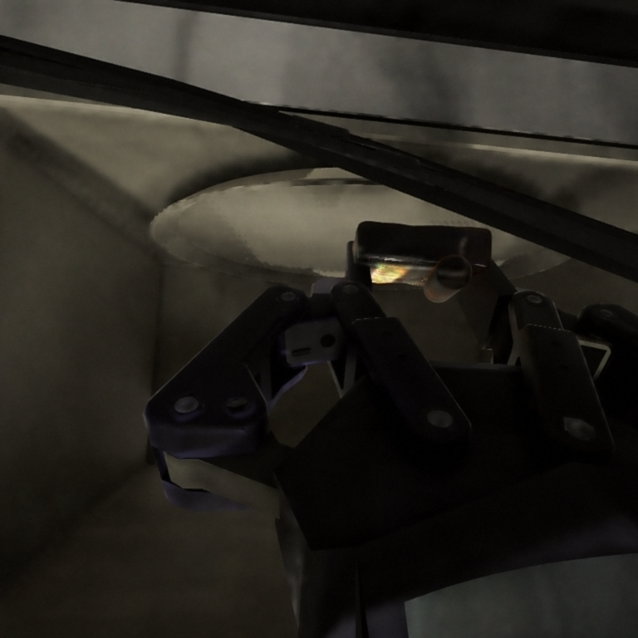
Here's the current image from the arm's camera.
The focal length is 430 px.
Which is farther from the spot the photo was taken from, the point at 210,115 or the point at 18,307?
the point at 18,307
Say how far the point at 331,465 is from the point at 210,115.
approximately 2.8 inches
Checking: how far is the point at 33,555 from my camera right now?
approximately 9.3 inches
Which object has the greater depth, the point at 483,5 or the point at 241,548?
the point at 241,548
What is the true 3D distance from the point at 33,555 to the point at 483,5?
approximately 13.9 inches
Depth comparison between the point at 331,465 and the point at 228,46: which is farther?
the point at 228,46
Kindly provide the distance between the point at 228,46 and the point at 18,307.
approximately 6.1 inches
